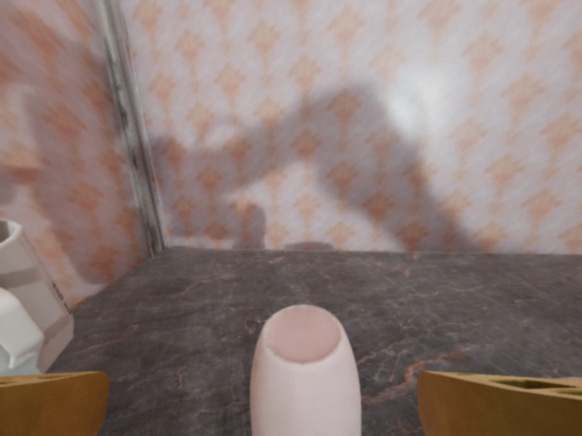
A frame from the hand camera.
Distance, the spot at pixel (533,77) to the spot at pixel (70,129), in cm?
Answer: 75.8 cm.
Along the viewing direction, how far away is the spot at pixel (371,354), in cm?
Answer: 24.9 cm.
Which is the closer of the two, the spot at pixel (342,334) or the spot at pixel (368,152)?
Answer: The spot at pixel (342,334).
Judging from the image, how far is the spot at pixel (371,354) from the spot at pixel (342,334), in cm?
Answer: 13.8 cm.
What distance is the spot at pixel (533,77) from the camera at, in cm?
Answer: 37.3 cm.
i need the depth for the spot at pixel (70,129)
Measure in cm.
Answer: 38.8 cm.
